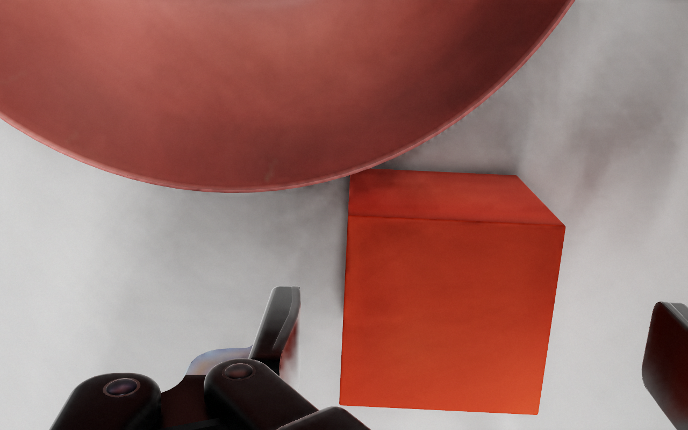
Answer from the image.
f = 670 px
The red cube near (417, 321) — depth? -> 17.2 cm.
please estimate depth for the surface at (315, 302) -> 22.9 cm.
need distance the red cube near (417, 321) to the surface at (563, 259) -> 7.6 cm.
